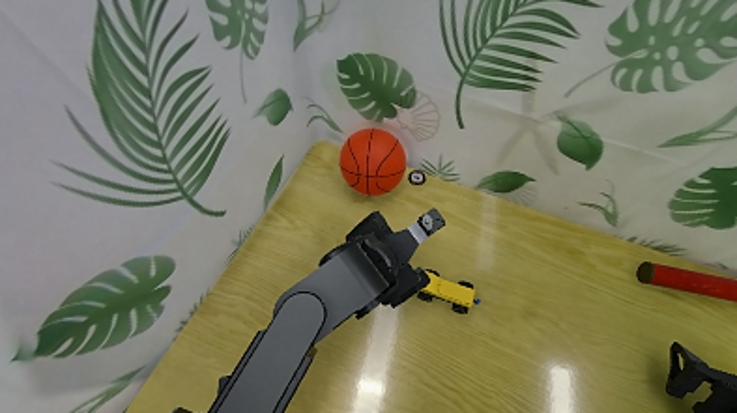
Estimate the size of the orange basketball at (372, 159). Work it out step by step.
Real size ≈ 12.3 cm
Endpoints: (372, 127), (372, 195)
Size in the image = 195 − 127 = 68 px
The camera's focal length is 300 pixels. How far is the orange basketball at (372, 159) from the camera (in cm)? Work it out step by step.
Distance from the camera = focal length × real size / size in the image = 300 × 12.3 / 68 = 54.3 cm
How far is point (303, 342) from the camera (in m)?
0.271
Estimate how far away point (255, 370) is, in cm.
25.9
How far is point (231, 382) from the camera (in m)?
0.263
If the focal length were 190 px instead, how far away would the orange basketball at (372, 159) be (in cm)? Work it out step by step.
Distance from the camera = focal length × real size / size in the image = 190 × 12.3 / 68 = 34.4 cm
